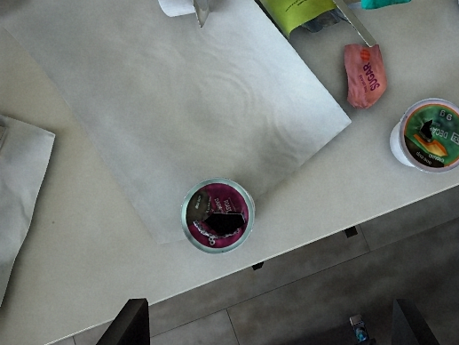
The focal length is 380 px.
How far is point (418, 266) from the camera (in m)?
1.13
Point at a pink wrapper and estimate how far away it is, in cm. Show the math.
Location: (363, 59)
Opposite edges: (348, 77), (385, 74)
Apparent size = √((385 − 348)² + (77 − 74)²) = 37 px
Physical size ≈ 3.1 cm
Depth = focal length × physical size / apparent size = 380 × 3.1 / 37 = 31.8 cm
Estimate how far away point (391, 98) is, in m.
0.30
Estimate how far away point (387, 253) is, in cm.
113.5
